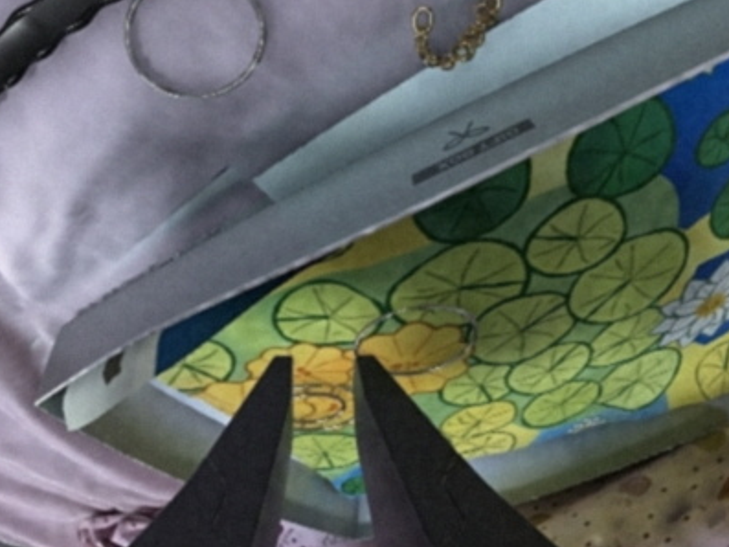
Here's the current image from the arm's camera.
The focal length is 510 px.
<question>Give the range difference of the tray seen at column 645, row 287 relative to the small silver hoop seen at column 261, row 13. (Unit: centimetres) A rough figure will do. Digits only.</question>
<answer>9</answer>
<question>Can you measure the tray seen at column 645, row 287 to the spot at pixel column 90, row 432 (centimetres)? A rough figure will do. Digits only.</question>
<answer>23</answer>
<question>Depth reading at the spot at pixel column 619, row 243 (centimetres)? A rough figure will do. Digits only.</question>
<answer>17</answer>
